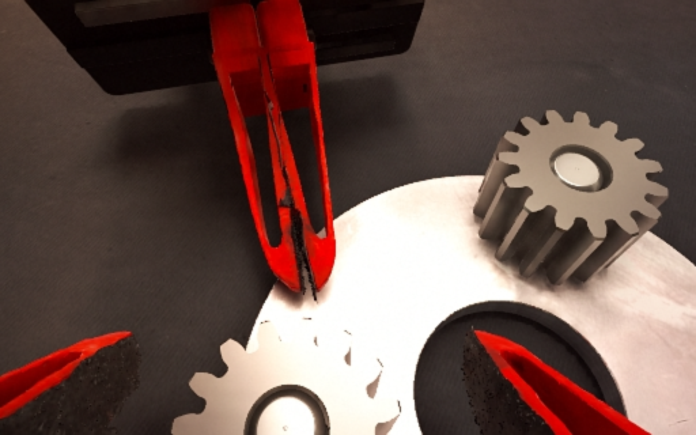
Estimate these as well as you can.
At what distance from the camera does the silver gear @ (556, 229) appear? 4.1 in
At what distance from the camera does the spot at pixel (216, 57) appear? 4.7 in
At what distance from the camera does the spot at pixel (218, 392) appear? 3.3 in
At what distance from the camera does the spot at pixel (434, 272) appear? 5.0 in
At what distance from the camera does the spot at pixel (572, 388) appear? 2.4 in
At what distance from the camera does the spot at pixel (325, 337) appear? 4.6 in
